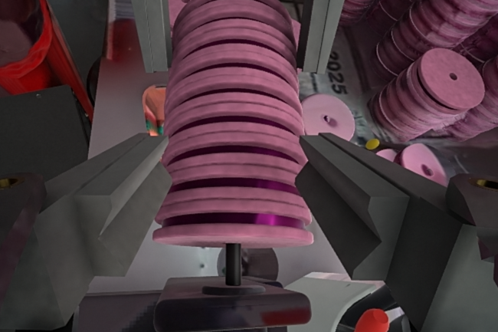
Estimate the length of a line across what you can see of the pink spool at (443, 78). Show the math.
Actual size ~ 8.5 cm
Opposite edges: (421, 55), (472, 107)
Apparent size = sqrt((472 - 421)**2 + (107 - 55)**2) = 73 px
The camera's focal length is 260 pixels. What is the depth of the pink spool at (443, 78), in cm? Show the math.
Distance from the camera = focal length * actual size / apparent size = 260 * 8.5 / 73 = 30.3 cm
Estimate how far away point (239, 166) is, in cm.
11.6
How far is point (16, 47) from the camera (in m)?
0.586
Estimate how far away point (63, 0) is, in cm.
110.6
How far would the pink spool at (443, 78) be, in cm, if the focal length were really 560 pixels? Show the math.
Distance from the camera = focal length * actual size / apparent size = 560 * 8.5 / 73 = 65.2 cm
